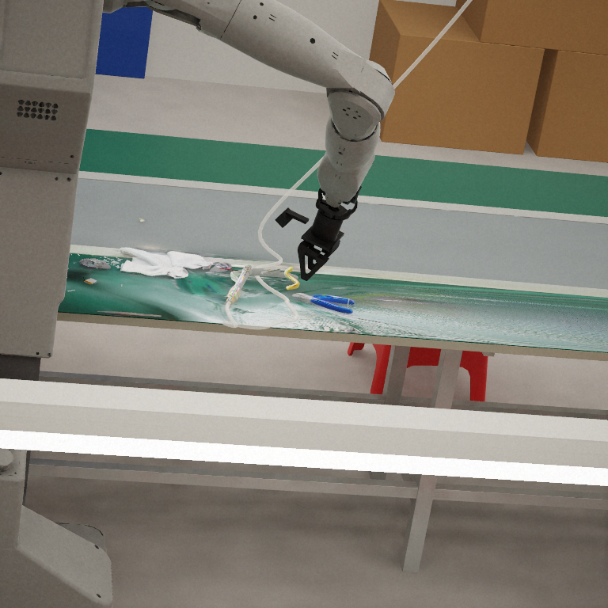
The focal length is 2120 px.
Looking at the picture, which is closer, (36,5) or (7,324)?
(36,5)

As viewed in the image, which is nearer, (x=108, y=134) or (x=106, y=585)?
(x=106, y=585)

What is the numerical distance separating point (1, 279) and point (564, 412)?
1929mm

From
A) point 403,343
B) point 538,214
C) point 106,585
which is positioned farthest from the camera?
point 538,214

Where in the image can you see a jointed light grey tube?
[267,272]

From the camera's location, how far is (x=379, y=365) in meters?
5.866

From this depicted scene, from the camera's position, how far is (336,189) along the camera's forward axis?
4.307 metres

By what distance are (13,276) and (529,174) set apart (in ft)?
6.139

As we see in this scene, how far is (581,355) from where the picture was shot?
4.530 meters

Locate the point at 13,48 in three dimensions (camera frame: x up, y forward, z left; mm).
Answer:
(443, 3672, 505)

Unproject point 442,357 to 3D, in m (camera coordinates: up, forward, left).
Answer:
(-0.122, 4.841, -0.318)

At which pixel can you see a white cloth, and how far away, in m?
(146, 264), 4.591 m

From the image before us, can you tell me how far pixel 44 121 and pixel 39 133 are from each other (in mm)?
42

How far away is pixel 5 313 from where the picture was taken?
13.331ft

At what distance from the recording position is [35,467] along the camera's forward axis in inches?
189.15

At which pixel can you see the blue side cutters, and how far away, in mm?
[318, 299], 4529 mm

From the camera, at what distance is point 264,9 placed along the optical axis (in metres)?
3.871

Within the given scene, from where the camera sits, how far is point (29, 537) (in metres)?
4.085

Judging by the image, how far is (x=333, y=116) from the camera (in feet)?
13.200

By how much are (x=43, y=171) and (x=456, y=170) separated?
172.9 cm
